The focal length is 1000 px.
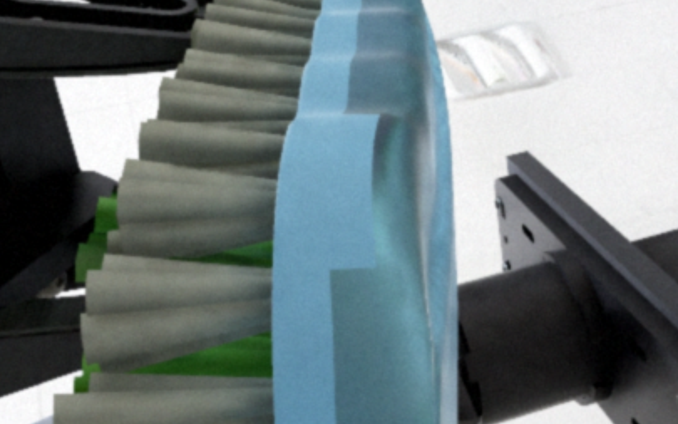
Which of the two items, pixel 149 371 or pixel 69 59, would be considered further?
pixel 69 59

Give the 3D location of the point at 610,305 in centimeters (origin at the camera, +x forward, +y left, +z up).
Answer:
(39.4, -10.9, -3.8)

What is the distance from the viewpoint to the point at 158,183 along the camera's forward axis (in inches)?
3.92

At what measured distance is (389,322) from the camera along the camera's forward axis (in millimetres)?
86

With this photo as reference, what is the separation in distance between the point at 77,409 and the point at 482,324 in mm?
326

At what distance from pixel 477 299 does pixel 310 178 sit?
1.073 feet

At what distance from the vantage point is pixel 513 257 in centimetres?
51.2

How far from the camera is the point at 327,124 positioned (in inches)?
3.94

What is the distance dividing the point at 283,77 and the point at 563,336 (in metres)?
0.30

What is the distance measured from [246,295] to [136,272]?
0.01 m

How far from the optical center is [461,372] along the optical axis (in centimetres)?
40.6

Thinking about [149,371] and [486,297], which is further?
[486,297]

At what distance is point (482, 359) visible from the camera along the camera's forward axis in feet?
1.31

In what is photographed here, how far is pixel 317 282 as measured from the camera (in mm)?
88

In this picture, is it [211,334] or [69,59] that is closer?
[211,334]

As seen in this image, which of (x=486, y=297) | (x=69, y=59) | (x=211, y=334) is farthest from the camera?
(x=486, y=297)

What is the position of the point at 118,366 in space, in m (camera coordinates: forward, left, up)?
(0.095, 0.020, -0.014)

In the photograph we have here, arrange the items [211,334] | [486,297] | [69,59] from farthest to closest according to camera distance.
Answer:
1. [486,297]
2. [69,59]
3. [211,334]

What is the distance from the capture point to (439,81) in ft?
0.48

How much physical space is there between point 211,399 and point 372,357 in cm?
1.6

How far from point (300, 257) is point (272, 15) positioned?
0.224 feet

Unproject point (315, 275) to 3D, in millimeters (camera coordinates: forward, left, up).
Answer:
(88, 2, -6)

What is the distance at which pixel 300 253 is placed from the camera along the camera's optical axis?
8.9cm
